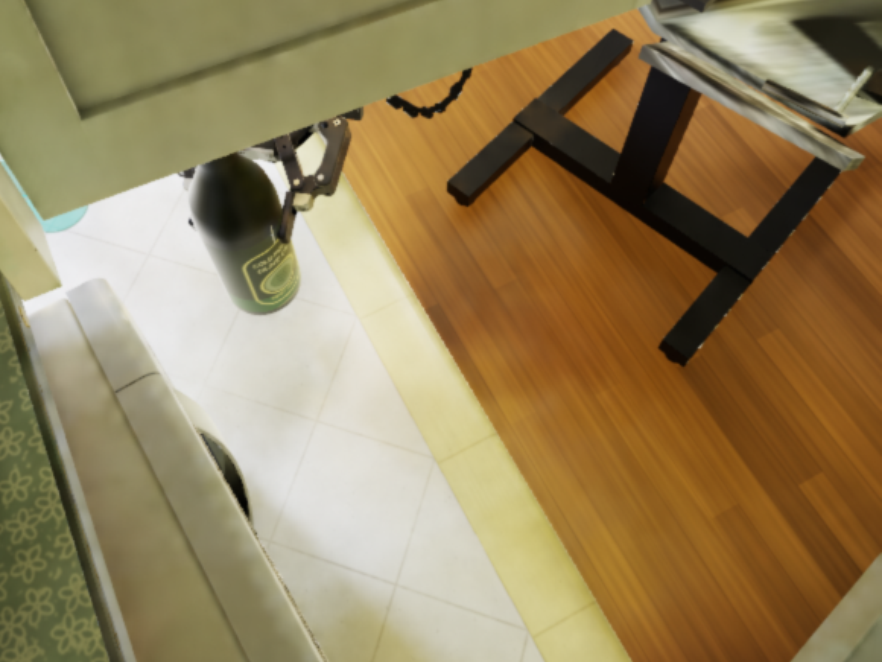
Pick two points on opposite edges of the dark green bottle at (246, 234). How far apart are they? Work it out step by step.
Physical span ≈ 6.1 cm
Opposite edges: (205, 249), (281, 222)
Apparent span = √((281 − 205)² + (249 − 222)²) = 81 px
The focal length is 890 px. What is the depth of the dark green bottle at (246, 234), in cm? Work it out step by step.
Distance from the camera = focal length × physical span / apparent span = 890 × 6.1 / 81 = 67.0 cm
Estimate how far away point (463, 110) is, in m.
2.088
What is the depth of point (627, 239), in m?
1.899
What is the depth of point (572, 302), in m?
1.822
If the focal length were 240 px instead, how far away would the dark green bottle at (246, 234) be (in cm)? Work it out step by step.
Distance from the camera = focal length × physical span / apparent span = 240 × 6.1 / 81 = 18.1 cm
